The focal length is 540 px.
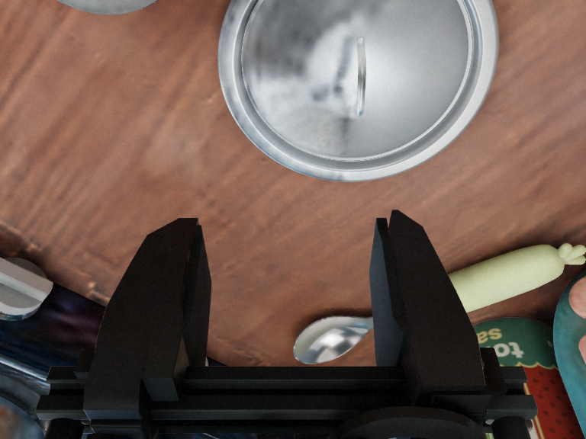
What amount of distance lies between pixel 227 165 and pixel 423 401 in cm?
14.5

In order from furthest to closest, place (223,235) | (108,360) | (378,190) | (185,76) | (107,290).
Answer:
(107,290) → (223,235) → (378,190) → (185,76) → (108,360)

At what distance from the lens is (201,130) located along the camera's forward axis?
0.706 ft

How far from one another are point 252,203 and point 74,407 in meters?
0.141

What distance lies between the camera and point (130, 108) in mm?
210

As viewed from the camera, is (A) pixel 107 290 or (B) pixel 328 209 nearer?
(B) pixel 328 209

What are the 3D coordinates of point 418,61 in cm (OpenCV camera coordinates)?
(4.4, -5.5, 18.9)

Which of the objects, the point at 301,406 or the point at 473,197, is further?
the point at 473,197

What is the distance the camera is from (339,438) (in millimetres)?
98

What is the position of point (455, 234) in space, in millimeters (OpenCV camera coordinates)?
(74, 7, 247)

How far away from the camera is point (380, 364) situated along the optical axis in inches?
5.04

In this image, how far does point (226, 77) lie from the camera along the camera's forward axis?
0.637 feet

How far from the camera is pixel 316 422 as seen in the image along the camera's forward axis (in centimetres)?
11.2

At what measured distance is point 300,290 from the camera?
0.904 ft

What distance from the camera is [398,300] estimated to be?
115 millimetres

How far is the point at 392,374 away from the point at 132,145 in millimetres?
152

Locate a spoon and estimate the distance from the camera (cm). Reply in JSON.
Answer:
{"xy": [499, 283], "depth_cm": 24.4}

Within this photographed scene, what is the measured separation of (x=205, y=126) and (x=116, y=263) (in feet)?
0.312
